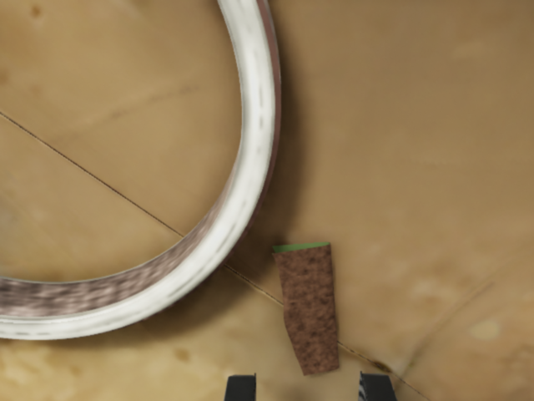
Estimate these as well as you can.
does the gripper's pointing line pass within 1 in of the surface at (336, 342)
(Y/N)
Y

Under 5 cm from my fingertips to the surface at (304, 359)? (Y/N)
Y

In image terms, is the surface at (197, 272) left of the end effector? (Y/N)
Y

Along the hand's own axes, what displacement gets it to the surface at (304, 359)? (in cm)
0.1 right, 1.2 down, 3.3 forward

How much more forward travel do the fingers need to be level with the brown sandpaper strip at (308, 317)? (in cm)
3.0

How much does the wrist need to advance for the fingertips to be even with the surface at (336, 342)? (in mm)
34

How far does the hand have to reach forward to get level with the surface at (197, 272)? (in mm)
7

